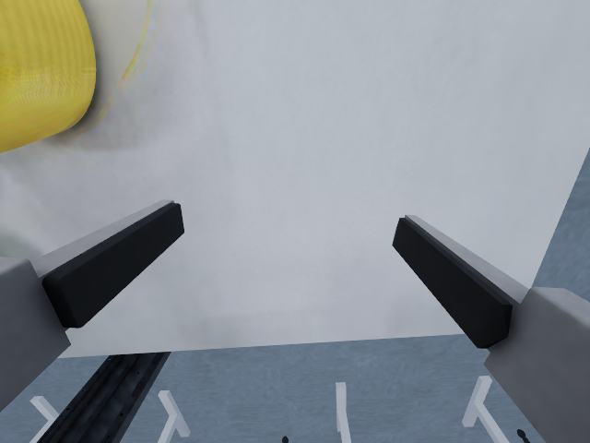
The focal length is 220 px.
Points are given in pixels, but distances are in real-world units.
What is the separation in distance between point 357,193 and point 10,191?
397 millimetres

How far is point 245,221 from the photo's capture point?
259 mm

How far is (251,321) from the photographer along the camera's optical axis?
12.68 inches

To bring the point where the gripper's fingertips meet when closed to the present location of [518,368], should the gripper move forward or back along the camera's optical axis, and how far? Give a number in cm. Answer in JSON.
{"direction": "back", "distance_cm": 4.3}

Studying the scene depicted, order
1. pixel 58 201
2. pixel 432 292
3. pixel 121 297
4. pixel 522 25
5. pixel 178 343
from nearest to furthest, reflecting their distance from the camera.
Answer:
pixel 432 292
pixel 522 25
pixel 58 201
pixel 121 297
pixel 178 343

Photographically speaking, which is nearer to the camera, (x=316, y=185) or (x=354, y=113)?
(x=354, y=113)

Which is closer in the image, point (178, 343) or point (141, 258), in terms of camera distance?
point (141, 258)

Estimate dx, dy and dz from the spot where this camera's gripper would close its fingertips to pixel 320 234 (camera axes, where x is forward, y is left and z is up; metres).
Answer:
(0.182, -0.033, -0.015)

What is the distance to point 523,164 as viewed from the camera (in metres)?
0.230

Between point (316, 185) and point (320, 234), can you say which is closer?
point (316, 185)

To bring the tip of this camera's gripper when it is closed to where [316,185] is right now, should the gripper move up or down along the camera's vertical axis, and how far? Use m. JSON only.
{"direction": "up", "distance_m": 0.042}

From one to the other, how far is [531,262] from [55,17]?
52.4 cm

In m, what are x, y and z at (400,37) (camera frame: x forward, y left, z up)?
(0.189, -0.093, 0.162)

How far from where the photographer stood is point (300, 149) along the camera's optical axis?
22.6cm

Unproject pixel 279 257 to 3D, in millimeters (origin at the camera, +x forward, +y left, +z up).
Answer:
(278, 20, -46)

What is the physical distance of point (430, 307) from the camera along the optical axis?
308mm

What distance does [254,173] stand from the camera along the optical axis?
0.236 meters

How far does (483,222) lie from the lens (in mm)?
257

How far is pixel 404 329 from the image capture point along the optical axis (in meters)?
0.325

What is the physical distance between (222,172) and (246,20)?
13.5cm

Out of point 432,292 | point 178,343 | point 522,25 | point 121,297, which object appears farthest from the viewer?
point 178,343

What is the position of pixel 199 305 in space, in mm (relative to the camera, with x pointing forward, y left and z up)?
(311, 138, -122)

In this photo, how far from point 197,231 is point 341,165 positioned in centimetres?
18.7

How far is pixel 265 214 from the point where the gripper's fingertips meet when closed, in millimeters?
175

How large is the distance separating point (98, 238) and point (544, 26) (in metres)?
0.341

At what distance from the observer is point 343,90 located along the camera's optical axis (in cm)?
20.5
